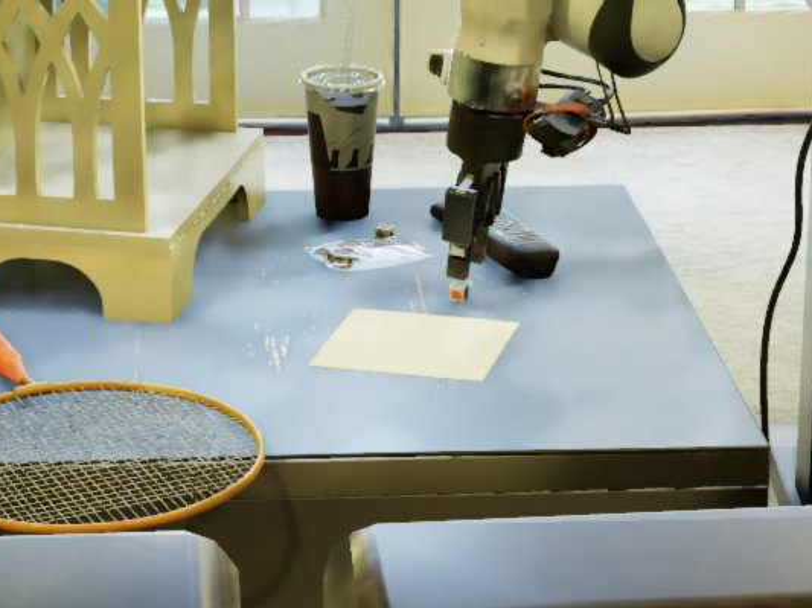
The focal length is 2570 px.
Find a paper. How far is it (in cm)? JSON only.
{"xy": [404, 337], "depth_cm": 246.0}
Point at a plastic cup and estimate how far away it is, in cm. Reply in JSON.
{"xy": [335, 140], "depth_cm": 278.3}
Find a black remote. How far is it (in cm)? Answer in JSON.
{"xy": [530, 247], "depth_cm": 263.4}
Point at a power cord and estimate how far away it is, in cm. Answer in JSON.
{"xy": [811, 128], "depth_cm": 237.7}
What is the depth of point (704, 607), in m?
1.079
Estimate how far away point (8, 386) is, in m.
2.339
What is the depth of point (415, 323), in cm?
249.7
